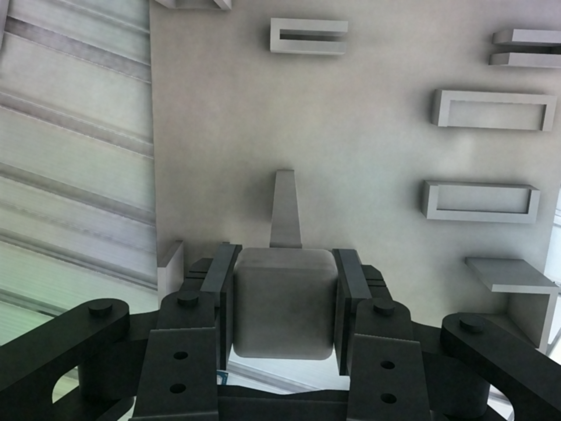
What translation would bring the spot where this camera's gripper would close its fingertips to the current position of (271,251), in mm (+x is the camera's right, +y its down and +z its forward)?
(-4, -11, -11)

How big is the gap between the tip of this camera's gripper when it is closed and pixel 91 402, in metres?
0.07

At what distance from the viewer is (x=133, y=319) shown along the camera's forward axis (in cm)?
11.7

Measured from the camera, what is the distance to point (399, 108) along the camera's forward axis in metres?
0.26

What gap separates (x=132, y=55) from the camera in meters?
0.27

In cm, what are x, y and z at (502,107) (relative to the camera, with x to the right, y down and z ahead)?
(11.0, -5.1, 24.9)

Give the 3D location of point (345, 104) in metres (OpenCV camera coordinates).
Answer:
(0.033, -0.054, 0.258)

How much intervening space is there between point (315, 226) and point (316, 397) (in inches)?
7.47

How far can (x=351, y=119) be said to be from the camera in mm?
260

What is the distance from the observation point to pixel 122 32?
0.27m

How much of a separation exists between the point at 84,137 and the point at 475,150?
0.698ft

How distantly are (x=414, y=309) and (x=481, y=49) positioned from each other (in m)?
0.14

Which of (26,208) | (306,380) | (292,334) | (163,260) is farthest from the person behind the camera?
(306,380)

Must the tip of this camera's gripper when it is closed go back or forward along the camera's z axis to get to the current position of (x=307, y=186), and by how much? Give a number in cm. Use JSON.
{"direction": "forward", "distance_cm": 11.4}

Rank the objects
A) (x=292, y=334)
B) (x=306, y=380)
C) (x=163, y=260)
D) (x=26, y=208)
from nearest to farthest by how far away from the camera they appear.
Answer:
(x=292, y=334), (x=163, y=260), (x=26, y=208), (x=306, y=380)

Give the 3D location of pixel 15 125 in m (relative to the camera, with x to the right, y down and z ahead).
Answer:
(-0.148, -0.047, 0.281)

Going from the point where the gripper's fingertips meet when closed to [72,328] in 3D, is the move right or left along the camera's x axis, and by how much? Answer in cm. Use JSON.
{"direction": "left", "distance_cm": 4.4}

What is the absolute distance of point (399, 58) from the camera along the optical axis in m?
0.25

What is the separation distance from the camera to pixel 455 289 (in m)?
0.28

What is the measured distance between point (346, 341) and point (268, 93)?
16.2cm

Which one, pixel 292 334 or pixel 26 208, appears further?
pixel 26 208

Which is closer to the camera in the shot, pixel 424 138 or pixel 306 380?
pixel 424 138

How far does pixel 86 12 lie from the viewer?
26.3cm

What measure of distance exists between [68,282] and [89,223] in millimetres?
42

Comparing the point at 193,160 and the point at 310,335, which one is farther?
the point at 193,160

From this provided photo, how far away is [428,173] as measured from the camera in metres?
0.27
